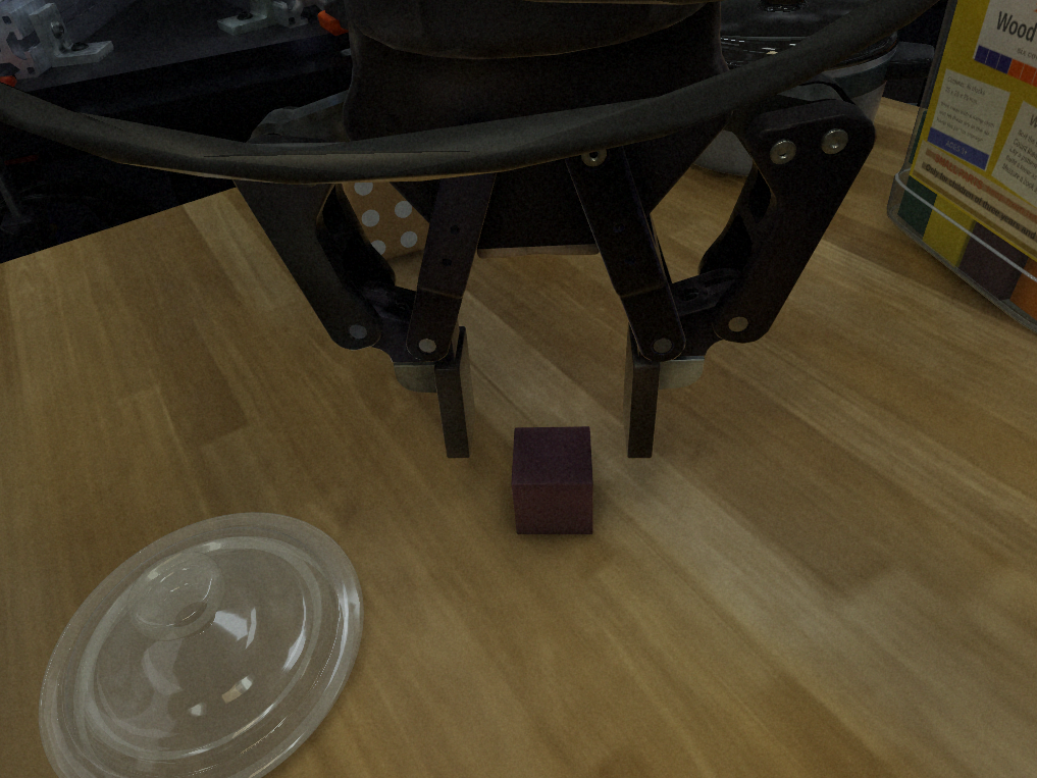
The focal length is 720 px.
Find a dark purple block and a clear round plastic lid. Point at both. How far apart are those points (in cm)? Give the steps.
Dark purple block: pixel (553, 501), depth ≈ 22.8 cm
Clear round plastic lid: pixel (254, 612), depth ≈ 20.7 cm
Difference across the image ≈ 9.3 cm
Depth difference = 22.8 - 20.7 = 2.1 cm
Straight-line distance = √(difference across the image² + depth difference²) = √(9.3² + 2.1²) = 9.5 cm
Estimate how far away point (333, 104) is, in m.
0.161
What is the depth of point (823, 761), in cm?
18.0
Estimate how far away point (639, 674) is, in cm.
20.1
